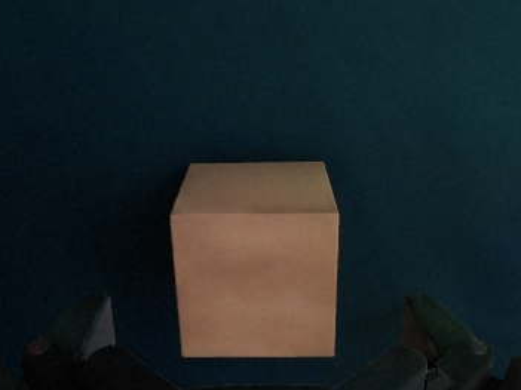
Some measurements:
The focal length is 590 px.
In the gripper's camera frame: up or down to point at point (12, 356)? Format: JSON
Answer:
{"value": "down"}
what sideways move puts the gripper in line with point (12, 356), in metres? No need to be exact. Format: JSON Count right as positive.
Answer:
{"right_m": -0.13}
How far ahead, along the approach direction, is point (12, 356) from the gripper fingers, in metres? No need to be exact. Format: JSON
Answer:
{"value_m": 0.07}
